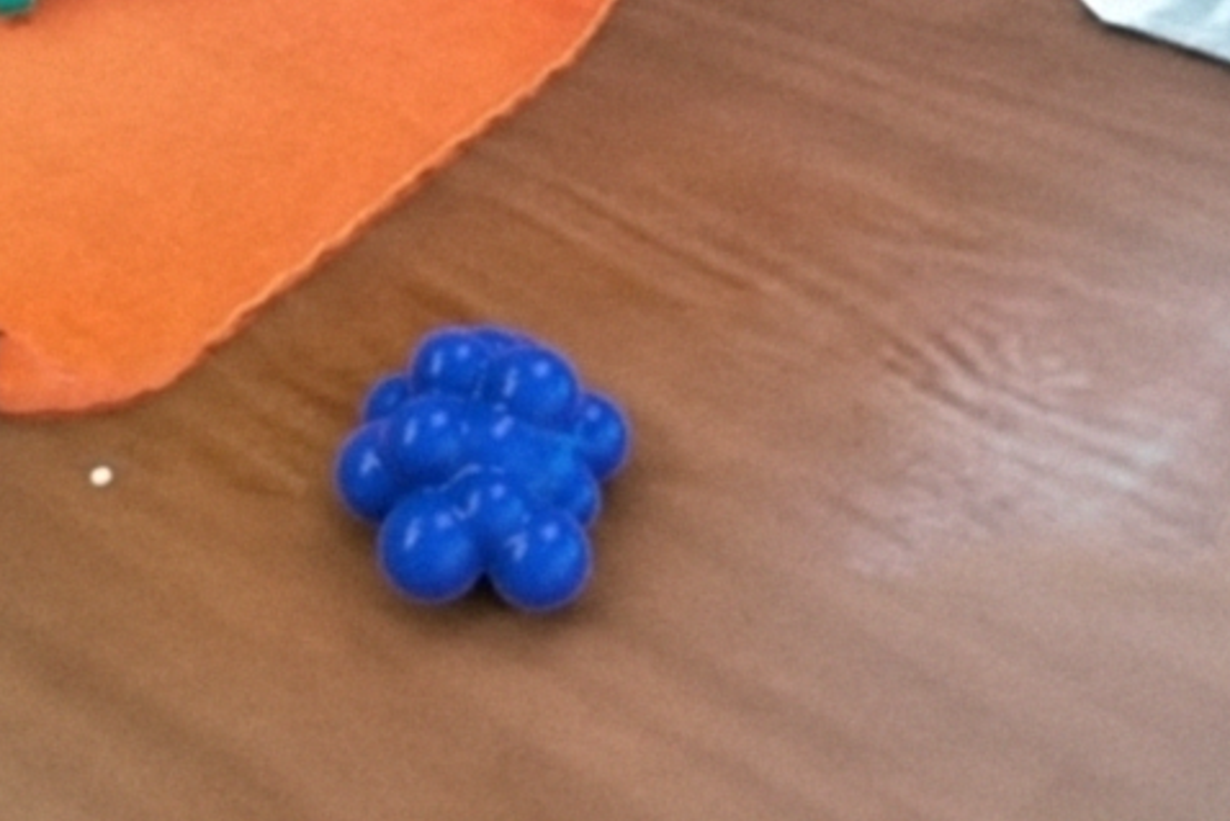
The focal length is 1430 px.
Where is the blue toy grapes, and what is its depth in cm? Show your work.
Location: (505, 433)
Opposite edges: (357, 431), (596, 507)
Apparent span = √((596 − 357)² + (507 − 431)²) = 251 px
True span ≈ 4.2 cm
Depth = focal length × true span / apparent span = 1430 × 4.2 / 251 = 23.9 cm
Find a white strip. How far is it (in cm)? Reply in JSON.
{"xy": [1159, 6], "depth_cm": 34.8}
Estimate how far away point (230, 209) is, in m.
0.308
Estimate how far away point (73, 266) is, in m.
0.296
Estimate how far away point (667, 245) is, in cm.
29.8
